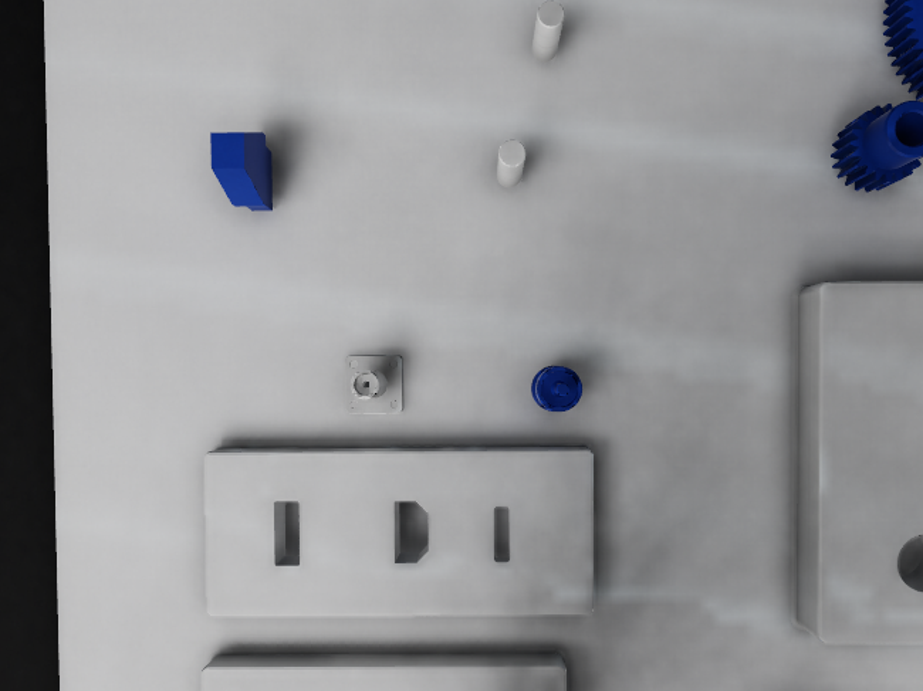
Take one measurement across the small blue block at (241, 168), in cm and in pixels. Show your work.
Real size ≈ 2.2 cm
Endpoints: (241, 131), (241, 207)
Size in pixels = 207 − 131 = 76 px
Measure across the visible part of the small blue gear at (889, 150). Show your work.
Real size ≈ 2.2 cm
Endpoints: (869, 110), (903, 178)
Size in pixels = √((903 − 869)² + (178 − 110)²) = 76 px
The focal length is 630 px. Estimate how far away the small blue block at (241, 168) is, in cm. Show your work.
Depth = focal length × real size ÷ size in pixels = 630 × 2.2 ÷ 76 = 18.2 cm
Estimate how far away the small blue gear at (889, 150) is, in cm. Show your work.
Depth = focal length × real size ÷ size in pixels = 630 × 2.2 ÷ 76 = 18.2 cm
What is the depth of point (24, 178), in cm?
20.0
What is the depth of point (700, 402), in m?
0.19
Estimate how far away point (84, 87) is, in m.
0.19
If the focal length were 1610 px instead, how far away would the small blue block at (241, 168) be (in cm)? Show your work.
Depth = focal length × real size ÷ size in pixels = 1610 × 2.2 ÷ 76 = 46.6 cm
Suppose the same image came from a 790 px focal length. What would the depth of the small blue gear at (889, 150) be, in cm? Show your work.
Depth = focal length × real size ÷ size in pixels = 790 × 2.2 ÷ 76 = 22.9 cm
